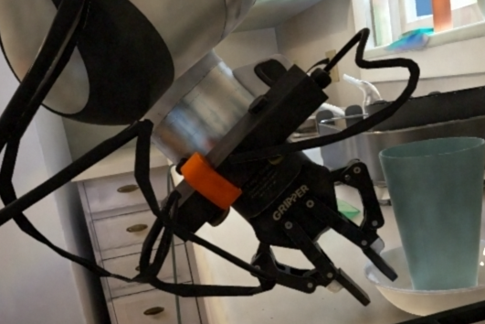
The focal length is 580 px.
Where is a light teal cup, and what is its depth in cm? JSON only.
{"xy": [437, 229], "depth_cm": 46.8}
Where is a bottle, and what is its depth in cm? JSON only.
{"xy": [377, 2], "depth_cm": 166.8}
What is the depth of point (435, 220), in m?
0.466
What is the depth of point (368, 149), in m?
0.858
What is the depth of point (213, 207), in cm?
39.4
